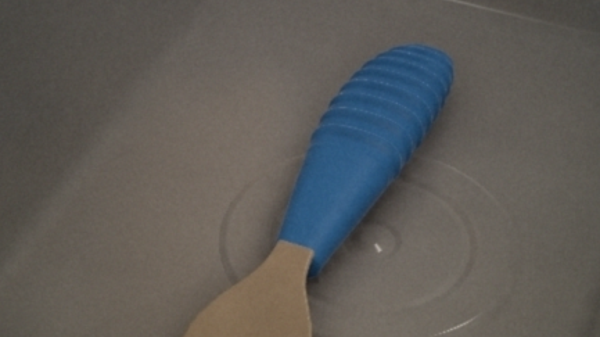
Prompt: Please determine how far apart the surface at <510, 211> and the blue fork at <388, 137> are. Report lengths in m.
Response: 0.033

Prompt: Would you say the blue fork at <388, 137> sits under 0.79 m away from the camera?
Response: Yes

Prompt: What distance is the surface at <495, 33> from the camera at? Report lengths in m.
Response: 0.422

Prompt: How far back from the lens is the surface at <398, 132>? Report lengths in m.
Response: 0.363

